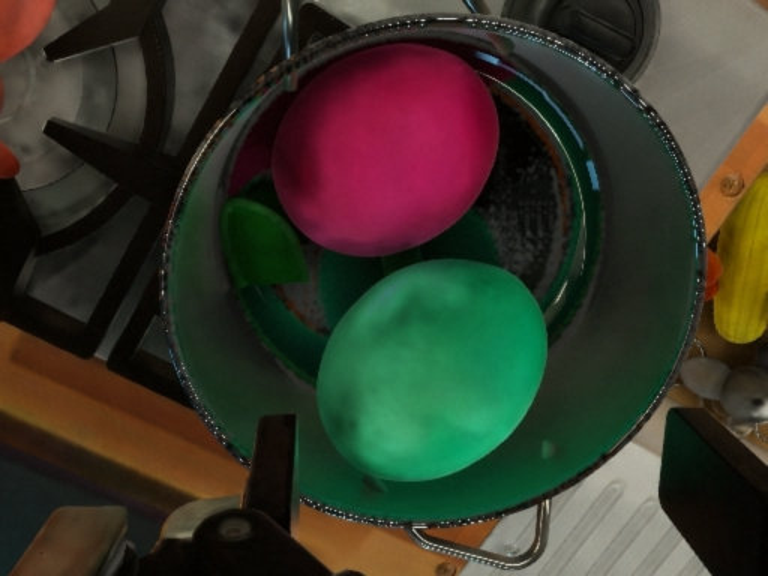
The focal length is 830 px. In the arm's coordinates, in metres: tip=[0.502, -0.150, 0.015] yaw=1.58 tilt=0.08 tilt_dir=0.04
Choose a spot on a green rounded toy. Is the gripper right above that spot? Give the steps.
Green rounded toy: at (393, 401)
Going straight down, the gripper lands at: (453, 360)
Gap right in the image ~ -0.014 m
Gap up in the image ~ -0.010 m
Image right, in the arm's axes = (cos(yaw), sin(yaw)) = (cos(1.58), sin(1.58)) = (-0.009, 1.000)
Image up, in the arm's axes = (-sin(yaw), cos(yaw)) = (-1.000, -0.009)
Move = gap right * image right + gap up * image up = -0.014 * (-0.009, 1.000) + (-0.010) * (-1.000, -0.009) = (0.010, -0.014) m
Goal = tip + move = (0.502, -0.150) + (0.010, -0.014) = (0.512, -0.164) m
Distance to move = sqrt(0.010**2 + (-0.014)**2) = 0.017 m
Lined up (within 0.02 m)? 0.017 < 0.02, so yes
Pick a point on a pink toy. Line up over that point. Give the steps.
Pink toy: at (387, 155)
Going straight down, the gripper lands at: (453, 360)
Gap right in the image ~ -0.015 m
Gap up in the image ~ 0.045 m
Image right, in the arm's axes = (cos(yaw), sin(yaw)) = (cos(1.58), sin(1.58)) = (-0.009, 1.000)
Image up, in the arm's axes = (-sin(yaw), cos(yaw)) = (-1.000, -0.009)
Move = gap right * image right + gap up * image up = -0.015 * (-0.009, 1.000) + 0.045 * (-1.000, -0.009) = (-0.045, -0.015) m
Goal = tip + move = (0.502, -0.150) + (-0.045, -0.015) = (0.457, -0.165) m
Distance to move = sqrt((-0.045)**2 + (-0.015)**2) = 0.047 m
Lined up to begin with (within 0.02 m)? 0.047 >= 0.02, so no
